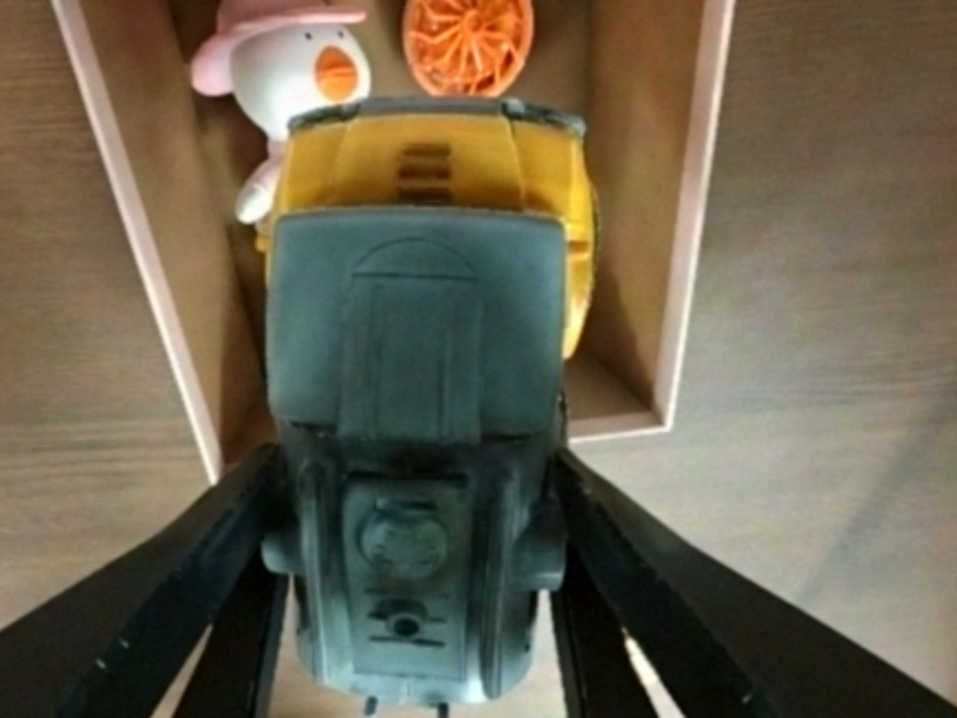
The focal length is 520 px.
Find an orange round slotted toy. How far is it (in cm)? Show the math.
Position in the image: (471, 9)
Endpoints: (403, 22), (531, 22)
Apparent size = 531 - 403 = 128 px
True size ≈ 5.1 cm
Distance = focal length * true size / apparent size = 520 * 5.1 / 128 = 20.7 cm
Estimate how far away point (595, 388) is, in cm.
24.1
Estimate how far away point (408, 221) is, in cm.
6.4
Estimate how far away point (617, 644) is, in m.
0.082
